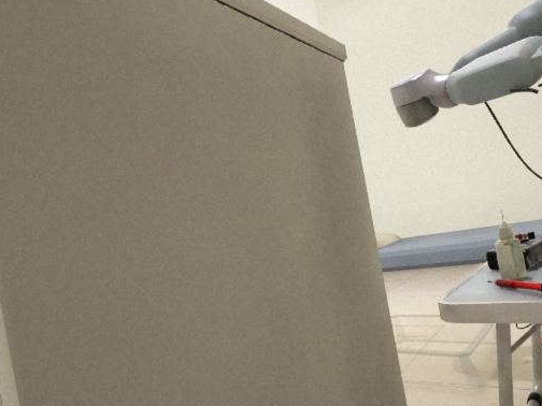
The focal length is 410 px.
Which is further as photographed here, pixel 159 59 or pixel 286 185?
pixel 286 185

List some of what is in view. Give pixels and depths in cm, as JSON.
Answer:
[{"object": "white plastic bottle", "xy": [512, 265], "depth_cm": 53.3}]

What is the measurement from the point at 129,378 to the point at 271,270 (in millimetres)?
140

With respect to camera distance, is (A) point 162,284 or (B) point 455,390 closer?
(A) point 162,284

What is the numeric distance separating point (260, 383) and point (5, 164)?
8.31 inches

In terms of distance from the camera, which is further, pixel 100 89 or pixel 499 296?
pixel 499 296

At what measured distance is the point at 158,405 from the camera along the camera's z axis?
224mm

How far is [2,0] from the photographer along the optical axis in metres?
0.204

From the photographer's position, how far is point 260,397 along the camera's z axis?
0.945 ft

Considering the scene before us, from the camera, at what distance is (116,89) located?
0.802 ft

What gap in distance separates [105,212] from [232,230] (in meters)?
0.098

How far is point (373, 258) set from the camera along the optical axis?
0.480 m

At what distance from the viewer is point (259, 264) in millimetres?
315

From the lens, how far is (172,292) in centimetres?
24.7

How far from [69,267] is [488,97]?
2.810 feet

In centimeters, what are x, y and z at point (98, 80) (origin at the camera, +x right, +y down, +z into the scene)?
(-9.5, -6.7, 23.6)

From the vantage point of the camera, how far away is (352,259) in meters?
0.437

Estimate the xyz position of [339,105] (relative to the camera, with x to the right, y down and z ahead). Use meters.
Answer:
(0.080, -0.110, 0.479)
